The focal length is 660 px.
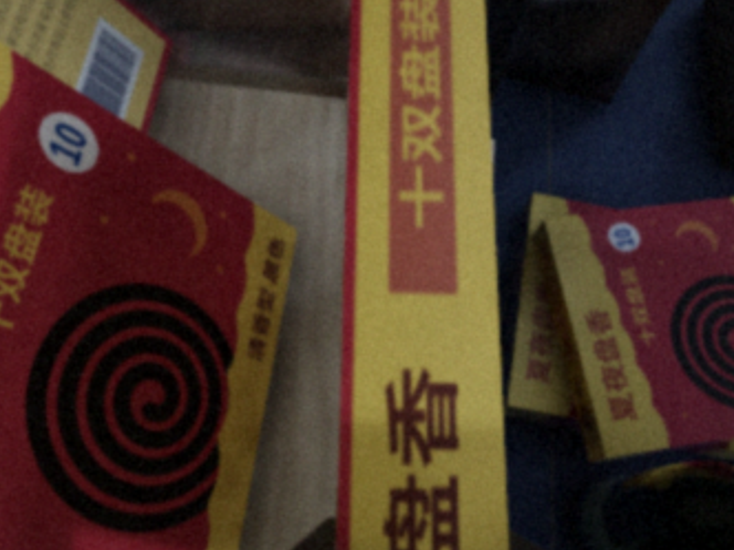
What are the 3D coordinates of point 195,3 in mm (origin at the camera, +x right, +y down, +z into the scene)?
(-76, -120, 306)

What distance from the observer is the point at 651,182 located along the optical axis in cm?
43.3

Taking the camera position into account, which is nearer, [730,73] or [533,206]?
[533,206]

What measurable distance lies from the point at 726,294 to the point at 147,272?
0.979 ft

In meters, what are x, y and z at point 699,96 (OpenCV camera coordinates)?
(0.227, -0.121, 0.462)

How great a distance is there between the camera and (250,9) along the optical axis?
311 mm

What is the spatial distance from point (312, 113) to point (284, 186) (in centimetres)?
4.0

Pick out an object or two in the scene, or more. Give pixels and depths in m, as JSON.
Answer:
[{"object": "dark bottle", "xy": [712, 515], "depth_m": 0.234}, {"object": "red yellow coil box", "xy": [403, 436], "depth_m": 0.089}]

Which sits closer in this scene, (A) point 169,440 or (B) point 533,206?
(A) point 169,440

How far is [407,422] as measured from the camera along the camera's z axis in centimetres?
9.0

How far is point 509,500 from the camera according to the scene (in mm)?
349

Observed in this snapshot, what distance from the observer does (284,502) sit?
0.240m

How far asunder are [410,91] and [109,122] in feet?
0.433

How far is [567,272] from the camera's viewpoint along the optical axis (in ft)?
1.157

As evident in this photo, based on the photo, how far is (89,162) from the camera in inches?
7.89

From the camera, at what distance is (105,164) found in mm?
204
